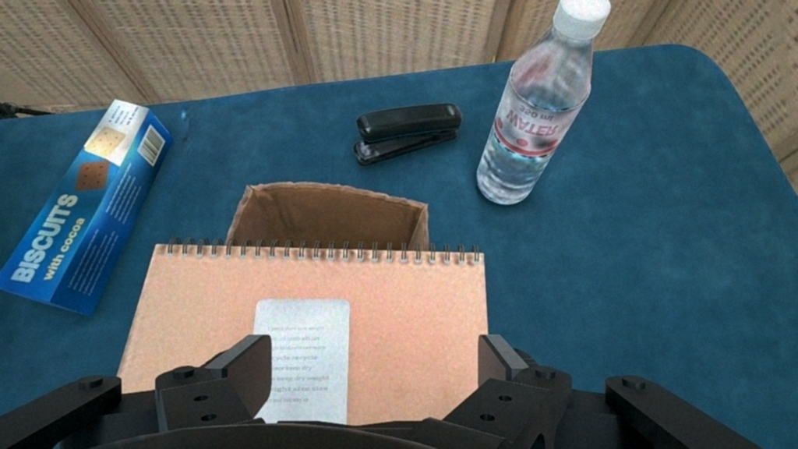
Q1. Tell me the up/down offset of the surface at <109, 162> relative to the end effector's line of sight in the wrist image. (Unit: millimetres)
A1. 107 mm up

Q2. Tell me the up/down offset of the clear water bottle at <555, 61> relative to the end effector's line of sight in the wrist image. (Unit: millimetres)
A2. 159 mm up

Q3. Tell me the up/down offset of the blue cookie box at <124, 143> relative to the end effector's line of sight in the wrist image. (Unit: millimetres)
A3. 128 mm up

Q4. Tell me the up/down offset of the black stapler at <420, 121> relative to the end effector's line of sight in the wrist image. (Unit: millimetres)
A4. 154 mm up

Q5. Tell me the up/down offset of the surface at <344, 372> relative to the end effector's line of sight in the wrist image. (Unit: millimetres)
A5. 37 mm down

Q6. Please report the distance between the fingertips and the surface at <729, 348>. (Unit: millimetres)
A6. approximately 416 mm

Q7. Sideways move to line up with the blue cookie box at <124, 143>, please. (Unit: millimetres)
A7. 268 mm to the left

Q8. Lateral offset direction of the clear water bottle at <555, 61> relative to the TCP: left or right?
A8. right

